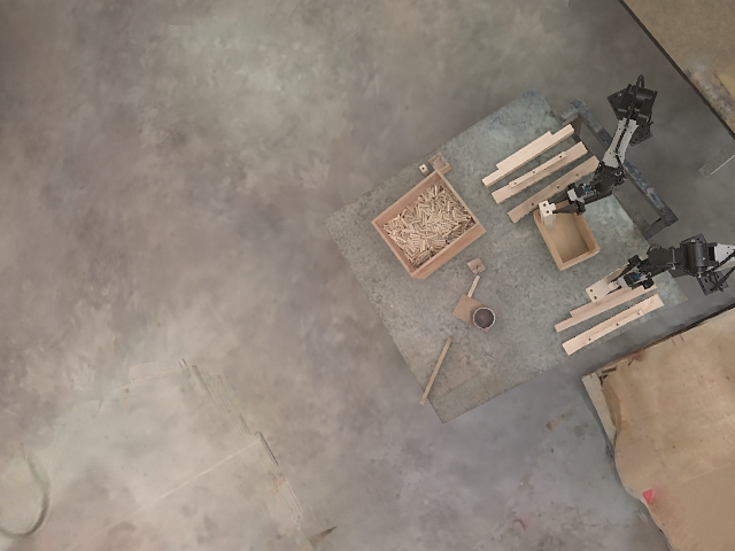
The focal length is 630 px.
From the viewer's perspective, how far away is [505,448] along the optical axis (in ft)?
10.280

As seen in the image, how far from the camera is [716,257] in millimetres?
1759

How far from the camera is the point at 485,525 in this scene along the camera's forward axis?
3.142m

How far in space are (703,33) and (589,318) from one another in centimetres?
113.8

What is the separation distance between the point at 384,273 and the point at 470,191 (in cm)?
47.7

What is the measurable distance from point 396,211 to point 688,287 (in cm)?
152.7

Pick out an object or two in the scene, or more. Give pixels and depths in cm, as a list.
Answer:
- wooden dowel box [461,246]: 238.4 cm

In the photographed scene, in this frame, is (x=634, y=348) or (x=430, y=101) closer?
(x=634, y=348)

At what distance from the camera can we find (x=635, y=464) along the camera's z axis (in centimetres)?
287.9

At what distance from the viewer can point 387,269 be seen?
255.6 centimetres

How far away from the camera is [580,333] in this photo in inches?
92.18

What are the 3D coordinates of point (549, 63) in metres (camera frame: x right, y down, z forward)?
(0.919, -1.070, 3.169)

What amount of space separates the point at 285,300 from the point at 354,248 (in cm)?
101.5

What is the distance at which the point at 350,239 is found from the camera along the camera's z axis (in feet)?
8.548

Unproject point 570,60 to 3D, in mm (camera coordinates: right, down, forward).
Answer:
(1015, -1078, 3143)

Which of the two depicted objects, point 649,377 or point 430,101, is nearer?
point 649,377

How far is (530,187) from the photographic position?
2418 mm

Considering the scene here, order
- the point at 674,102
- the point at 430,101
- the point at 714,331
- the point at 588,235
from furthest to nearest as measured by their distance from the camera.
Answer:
the point at 430,101 → the point at 674,102 → the point at 714,331 → the point at 588,235
